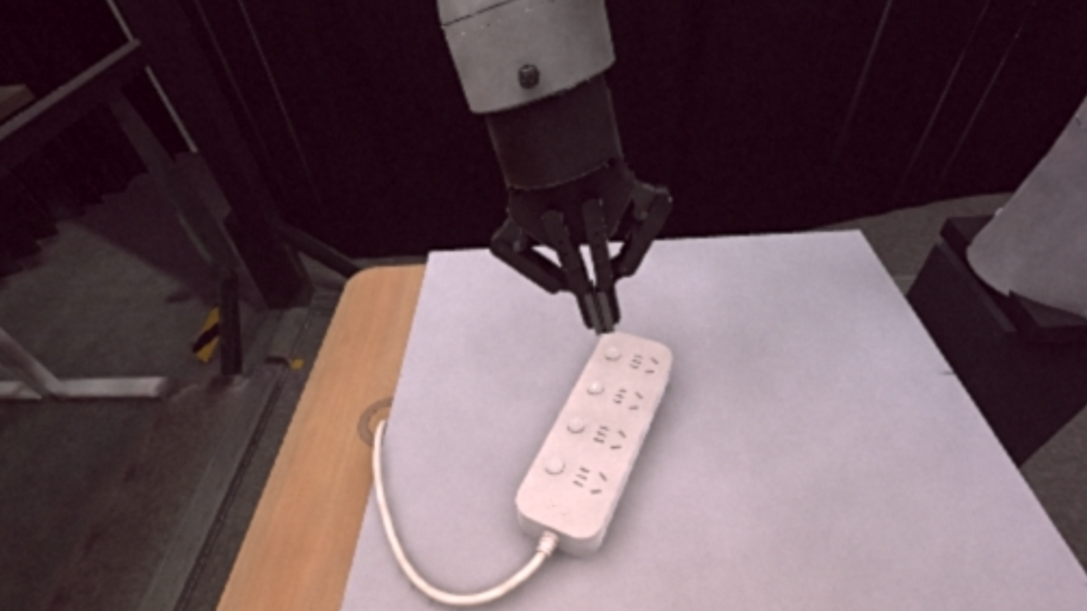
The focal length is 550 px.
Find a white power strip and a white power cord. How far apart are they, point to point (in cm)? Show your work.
White power strip: at (557, 479), depth: about 41.6 cm
White power cord: at (499, 590), depth: about 38.0 cm
Offset in the image plane: about 8.2 cm
Depth offset = 41.6 - 38.0 = 3.6 cm
Total distance = sqrt(offset in the image plane^2 + depth offset^2) = sqrt(8.2^2 + 3.6^2) = 9.0 cm
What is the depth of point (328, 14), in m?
1.362
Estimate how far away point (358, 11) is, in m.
1.318
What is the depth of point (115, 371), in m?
1.640
